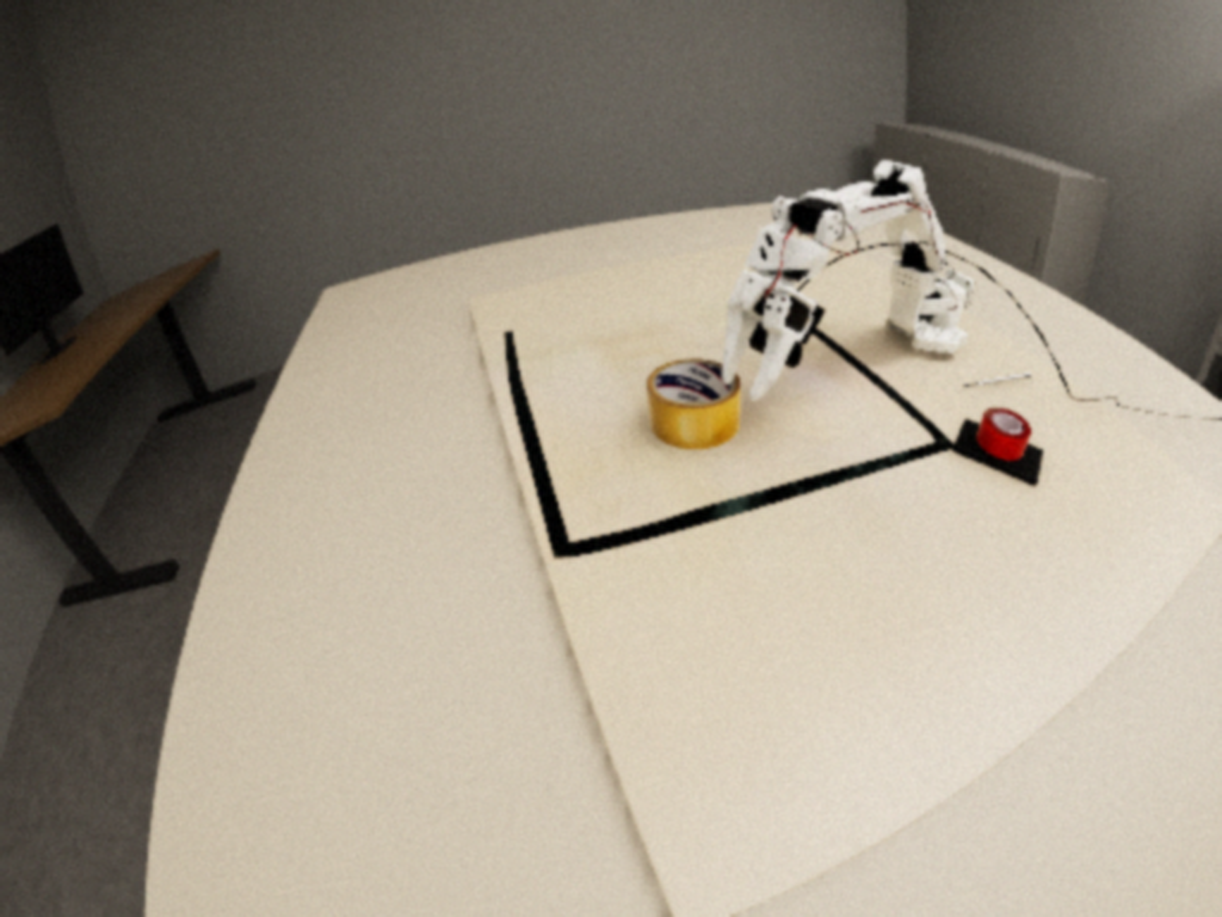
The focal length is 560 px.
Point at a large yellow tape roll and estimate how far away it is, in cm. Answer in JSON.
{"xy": [719, 407], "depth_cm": 50.1}
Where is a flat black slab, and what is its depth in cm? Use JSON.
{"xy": [1027, 466], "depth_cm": 44.4}
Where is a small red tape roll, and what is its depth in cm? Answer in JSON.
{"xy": [1006, 423], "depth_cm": 47.0}
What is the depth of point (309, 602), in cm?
43.3
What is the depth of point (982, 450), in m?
0.471
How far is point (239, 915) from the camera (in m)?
0.219
